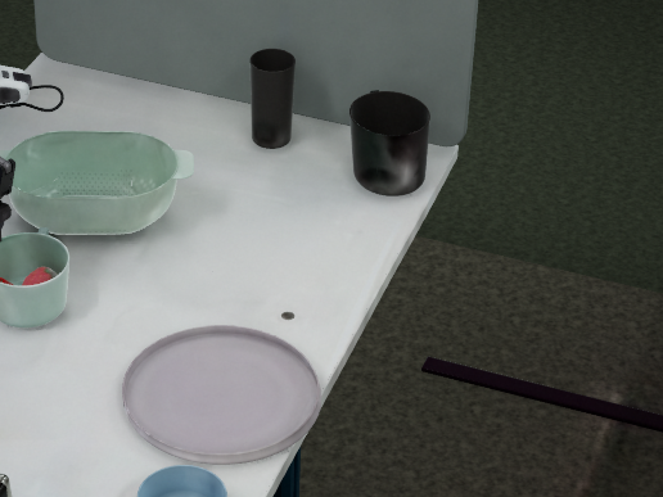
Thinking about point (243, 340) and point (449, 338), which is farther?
point (449, 338)

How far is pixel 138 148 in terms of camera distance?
2.992m

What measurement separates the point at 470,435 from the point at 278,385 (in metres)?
1.088

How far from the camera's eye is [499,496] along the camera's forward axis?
3562 mm

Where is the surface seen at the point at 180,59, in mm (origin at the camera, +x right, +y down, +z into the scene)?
(-251, -314, 3223)

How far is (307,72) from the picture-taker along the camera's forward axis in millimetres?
3151

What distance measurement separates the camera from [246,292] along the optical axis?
283.2 centimetres

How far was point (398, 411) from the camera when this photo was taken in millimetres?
3736

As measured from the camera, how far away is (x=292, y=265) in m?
2.887

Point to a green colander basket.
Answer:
[125,186]

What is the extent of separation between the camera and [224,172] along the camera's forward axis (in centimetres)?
307.0

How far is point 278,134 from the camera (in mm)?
3107

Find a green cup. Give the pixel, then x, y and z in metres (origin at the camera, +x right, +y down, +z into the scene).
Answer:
[27, 258], at (-0.440, 0.015, 2.810)

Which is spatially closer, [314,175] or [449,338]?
[314,175]

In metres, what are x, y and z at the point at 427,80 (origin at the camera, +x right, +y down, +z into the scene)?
(0.152, -0.267, 3.082)

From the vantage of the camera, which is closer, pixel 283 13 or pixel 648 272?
pixel 283 13

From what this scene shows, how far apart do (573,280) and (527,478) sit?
61.4 cm

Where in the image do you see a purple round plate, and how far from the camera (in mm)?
[221,369], 2690 mm

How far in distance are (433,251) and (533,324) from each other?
0.306 m

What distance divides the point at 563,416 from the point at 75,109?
1.162 meters
